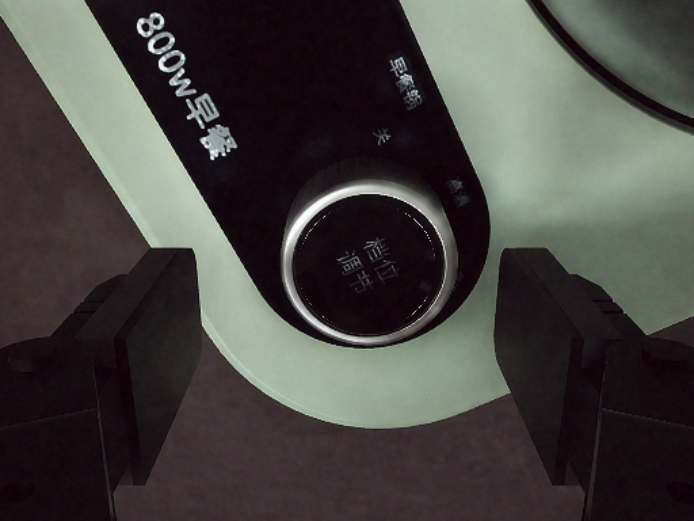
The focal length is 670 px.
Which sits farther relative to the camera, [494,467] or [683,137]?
[494,467]

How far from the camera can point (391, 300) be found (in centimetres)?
12.5

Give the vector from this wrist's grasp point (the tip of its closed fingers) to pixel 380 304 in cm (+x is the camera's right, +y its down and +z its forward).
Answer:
(0.6, 0.0, 0.7)

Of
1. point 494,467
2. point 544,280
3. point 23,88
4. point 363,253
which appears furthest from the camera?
point 494,467

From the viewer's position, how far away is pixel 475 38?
126 millimetres

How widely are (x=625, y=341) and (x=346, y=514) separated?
179 mm

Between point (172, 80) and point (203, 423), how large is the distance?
131mm

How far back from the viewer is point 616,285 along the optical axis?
144 mm

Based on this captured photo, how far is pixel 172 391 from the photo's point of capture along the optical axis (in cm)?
10.4

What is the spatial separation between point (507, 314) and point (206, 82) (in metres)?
0.07

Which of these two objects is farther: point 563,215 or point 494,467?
point 494,467

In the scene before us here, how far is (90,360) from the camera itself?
0.247 feet

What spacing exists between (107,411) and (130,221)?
126 mm

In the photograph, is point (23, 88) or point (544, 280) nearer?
point (544, 280)

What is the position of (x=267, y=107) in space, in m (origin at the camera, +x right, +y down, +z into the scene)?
(-0.015, -0.030, 0.130)

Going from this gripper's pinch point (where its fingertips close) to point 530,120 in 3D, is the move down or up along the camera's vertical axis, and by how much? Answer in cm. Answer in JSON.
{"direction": "up", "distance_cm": 3.5}

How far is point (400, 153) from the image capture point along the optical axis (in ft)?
0.44

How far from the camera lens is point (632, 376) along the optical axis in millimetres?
72

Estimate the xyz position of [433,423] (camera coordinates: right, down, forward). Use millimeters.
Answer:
(29, 54, 223)

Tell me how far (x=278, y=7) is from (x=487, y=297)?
7.3cm

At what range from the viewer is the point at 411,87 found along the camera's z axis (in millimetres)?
128

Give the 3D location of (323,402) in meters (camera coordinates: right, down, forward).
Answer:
(-0.005, 0.032, 0.154)

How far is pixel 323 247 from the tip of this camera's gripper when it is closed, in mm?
12

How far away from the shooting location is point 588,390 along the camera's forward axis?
81mm

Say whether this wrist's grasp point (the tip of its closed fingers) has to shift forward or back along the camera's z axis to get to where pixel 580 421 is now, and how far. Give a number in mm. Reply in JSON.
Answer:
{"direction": "back", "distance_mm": 34}

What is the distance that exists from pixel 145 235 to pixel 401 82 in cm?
6.1

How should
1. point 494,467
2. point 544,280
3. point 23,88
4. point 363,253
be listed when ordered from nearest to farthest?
point 544,280, point 363,253, point 23,88, point 494,467
